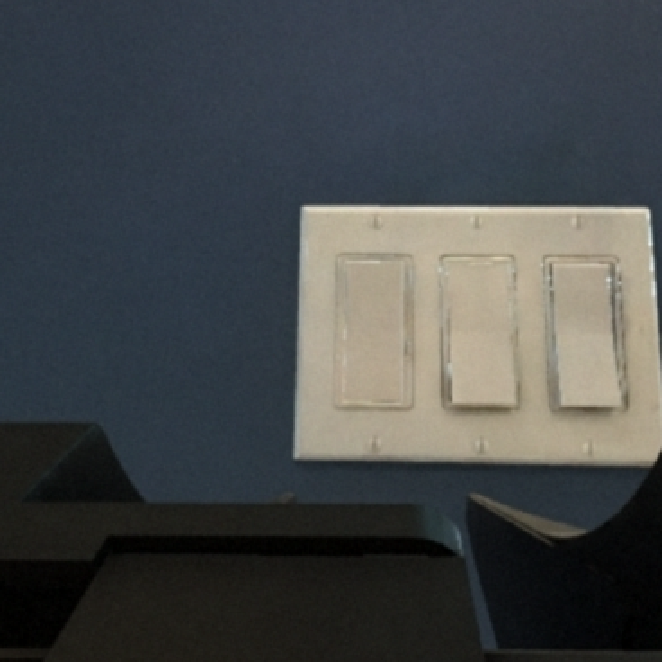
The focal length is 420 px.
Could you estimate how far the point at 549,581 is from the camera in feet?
0.28

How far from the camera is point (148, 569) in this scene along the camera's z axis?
39 millimetres

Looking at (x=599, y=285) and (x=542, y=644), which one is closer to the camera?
(x=542, y=644)

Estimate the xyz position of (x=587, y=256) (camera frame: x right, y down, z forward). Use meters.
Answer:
(0.117, -0.035, 0.171)

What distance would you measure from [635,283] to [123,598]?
8.08 inches

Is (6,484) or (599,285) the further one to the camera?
(599,285)

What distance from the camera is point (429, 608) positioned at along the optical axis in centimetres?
3.4

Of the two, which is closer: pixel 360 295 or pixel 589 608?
pixel 589 608

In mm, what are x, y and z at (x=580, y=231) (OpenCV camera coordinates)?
(114, -47, 170)

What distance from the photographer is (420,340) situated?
185mm

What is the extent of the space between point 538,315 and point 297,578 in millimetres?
171

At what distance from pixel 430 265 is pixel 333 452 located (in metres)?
0.09

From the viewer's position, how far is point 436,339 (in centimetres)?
18.4

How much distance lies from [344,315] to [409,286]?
3.2cm

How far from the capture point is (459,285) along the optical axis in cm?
17.9

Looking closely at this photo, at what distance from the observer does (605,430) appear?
0.584ft

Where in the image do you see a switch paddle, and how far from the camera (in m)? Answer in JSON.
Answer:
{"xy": [371, 342], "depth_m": 0.186}

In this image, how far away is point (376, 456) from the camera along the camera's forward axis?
0.631ft

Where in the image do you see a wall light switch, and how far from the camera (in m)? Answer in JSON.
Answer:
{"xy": [581, 232], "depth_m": 0.170}
